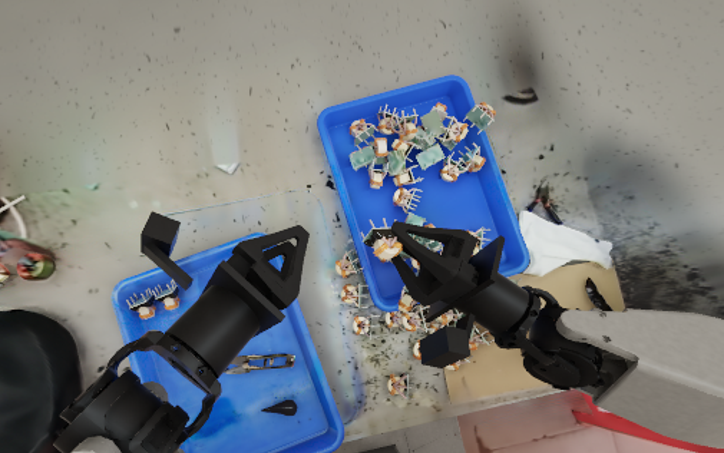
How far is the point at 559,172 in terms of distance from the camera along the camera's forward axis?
651 millimetres

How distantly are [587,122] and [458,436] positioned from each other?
83.0 centimetres

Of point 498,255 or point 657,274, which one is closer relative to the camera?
point 498,255

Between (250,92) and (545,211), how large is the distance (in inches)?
20.39

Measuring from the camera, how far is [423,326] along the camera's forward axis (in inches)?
19.97

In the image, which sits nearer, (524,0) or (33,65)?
(33,65)

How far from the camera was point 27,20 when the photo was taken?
1.711ft

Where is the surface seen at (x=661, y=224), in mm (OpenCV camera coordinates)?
(468, 7, 666)

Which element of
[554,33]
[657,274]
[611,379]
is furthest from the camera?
[554,33]

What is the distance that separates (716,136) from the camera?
72.3cm

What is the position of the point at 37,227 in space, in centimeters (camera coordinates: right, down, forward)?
(-50.2, 0.1, 45.5)

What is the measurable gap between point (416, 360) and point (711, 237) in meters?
0.529

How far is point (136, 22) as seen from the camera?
1.835ft

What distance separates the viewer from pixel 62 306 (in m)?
0.438

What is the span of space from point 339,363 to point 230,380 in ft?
0.540

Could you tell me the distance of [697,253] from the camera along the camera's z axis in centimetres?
66.7

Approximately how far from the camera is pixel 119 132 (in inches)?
20.20
